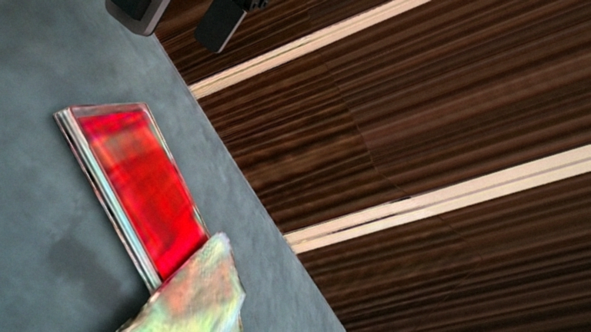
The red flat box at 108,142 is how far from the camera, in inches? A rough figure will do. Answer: 8 inches
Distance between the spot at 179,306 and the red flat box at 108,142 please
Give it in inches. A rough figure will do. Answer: 4 inches
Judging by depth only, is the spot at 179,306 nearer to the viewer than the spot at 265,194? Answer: yes
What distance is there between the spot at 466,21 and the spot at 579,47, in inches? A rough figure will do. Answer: 9 inches
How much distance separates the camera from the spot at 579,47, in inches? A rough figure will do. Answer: 27 inches
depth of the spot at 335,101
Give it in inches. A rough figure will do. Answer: 33 inches
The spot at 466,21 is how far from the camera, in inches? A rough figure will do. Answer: 31 inches
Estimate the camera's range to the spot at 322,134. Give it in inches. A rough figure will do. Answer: 32 inches
